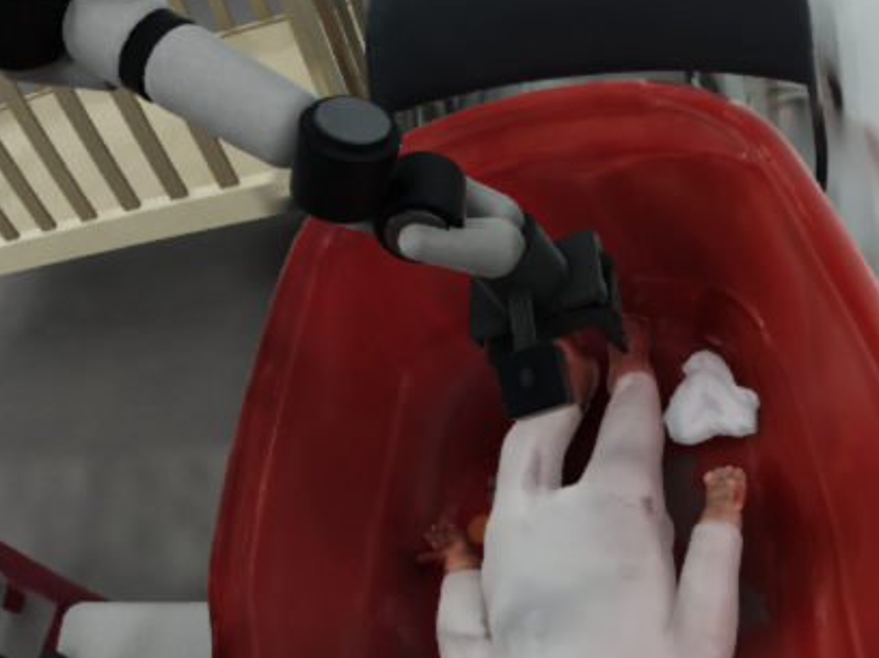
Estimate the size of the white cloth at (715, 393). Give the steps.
Real span: about 7.2 cm
Endpoints: (669, 401), (748, 388)
Apparent span = sqrt((748 - 669)^2 + (401 - 388)^2) = 80 px
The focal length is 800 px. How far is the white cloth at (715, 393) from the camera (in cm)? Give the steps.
Depth = focal length * real span / apparent span = 800 * 7.2 / 80 = 72.0 cm
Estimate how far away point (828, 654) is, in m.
0.503
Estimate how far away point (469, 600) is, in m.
0.579
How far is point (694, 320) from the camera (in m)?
0.758
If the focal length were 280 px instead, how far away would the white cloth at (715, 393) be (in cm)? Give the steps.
Depth = focal length * real span / apparent span = 280 * 7.2 / 80 = 25.2 cm
